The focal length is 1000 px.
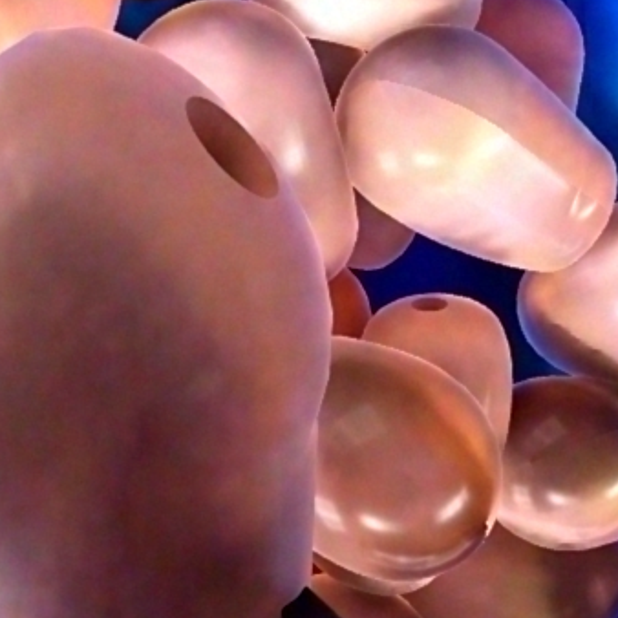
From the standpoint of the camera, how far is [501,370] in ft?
1.248

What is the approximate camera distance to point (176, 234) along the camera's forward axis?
0.270ft

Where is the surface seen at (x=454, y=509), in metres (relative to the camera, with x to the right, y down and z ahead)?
(0.041, 0.057, 0.310)

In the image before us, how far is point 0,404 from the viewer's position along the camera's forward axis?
0.257 feet

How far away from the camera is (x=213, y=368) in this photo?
83mm

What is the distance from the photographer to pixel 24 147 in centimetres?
7.9

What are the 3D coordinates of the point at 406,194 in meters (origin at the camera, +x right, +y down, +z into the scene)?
(0.033, -0.039, 0.347)

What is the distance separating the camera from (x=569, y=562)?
17.05 inches

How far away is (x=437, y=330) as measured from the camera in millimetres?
375

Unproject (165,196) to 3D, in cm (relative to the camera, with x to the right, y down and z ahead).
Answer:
(-1.2, -0.9, 8.3)

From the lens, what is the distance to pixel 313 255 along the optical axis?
0.102m

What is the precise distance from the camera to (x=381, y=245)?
0.412m
